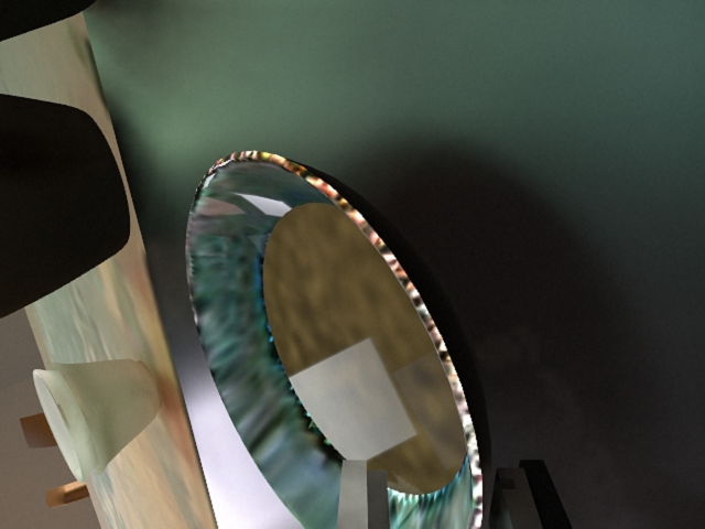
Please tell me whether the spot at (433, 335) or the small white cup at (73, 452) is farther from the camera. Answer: The small white cup at (73, 452).
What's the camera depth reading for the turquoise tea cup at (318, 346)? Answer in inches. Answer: 5.1 inches.
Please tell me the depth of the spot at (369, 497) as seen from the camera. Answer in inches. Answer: 3.4 inches.
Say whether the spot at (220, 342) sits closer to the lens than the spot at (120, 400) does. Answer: Yep.
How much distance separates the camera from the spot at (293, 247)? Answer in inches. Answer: 4.9 inches.
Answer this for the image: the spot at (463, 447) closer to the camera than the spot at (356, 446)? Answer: Yep.
